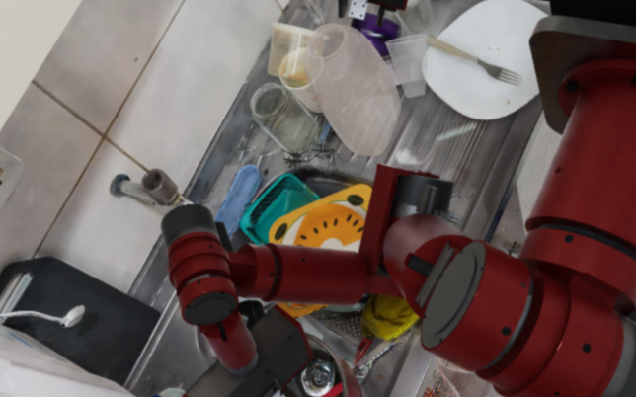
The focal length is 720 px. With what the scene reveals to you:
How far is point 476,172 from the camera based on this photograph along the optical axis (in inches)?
46.81

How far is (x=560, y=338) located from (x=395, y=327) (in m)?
0.565

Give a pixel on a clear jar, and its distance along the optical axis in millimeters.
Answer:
(265, 104), 1298 millimeters

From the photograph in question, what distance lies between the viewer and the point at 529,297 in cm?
54.2

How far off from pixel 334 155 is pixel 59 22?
71.6 cm

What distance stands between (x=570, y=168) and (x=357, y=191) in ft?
2.184

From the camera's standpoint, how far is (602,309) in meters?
0.557

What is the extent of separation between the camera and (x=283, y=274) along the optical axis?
0.757 metres

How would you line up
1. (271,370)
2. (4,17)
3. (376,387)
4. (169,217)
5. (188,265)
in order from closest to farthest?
(4,17) → (188,265) → (169,217) → (271,370) → (376,387)

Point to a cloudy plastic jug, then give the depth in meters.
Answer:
(354, 84), 1.097 meters

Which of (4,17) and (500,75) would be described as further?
(500,75)

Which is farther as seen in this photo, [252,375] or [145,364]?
[145,364]

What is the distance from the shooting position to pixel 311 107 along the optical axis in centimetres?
132.7

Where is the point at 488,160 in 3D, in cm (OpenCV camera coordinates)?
(27.7, -6.2, 119.0)

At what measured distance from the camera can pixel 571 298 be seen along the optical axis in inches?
21.63

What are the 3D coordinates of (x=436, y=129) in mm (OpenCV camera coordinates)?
(202, -118, 1249)

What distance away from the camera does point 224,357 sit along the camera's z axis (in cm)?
75.8

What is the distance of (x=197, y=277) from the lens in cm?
69.7

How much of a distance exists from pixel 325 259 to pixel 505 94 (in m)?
0.574
